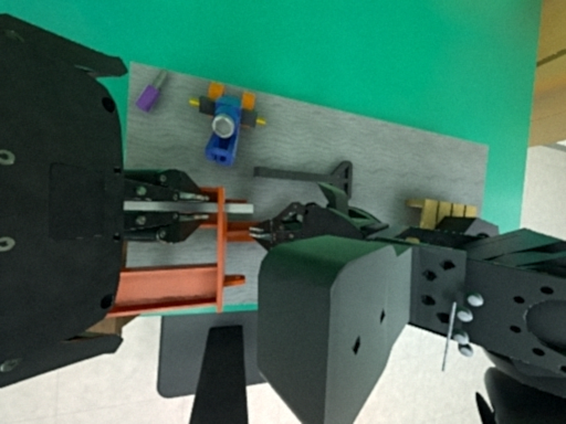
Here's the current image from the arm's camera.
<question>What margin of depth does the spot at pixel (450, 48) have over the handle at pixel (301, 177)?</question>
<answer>~190 mm</answer>
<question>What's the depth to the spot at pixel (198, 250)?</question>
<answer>~255 mm</answer>
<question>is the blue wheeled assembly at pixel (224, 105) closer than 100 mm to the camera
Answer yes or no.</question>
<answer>no</answer>
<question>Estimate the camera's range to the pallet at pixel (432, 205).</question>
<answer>~307 mm</answer>
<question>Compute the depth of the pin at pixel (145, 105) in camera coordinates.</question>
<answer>~220 mm</answer>
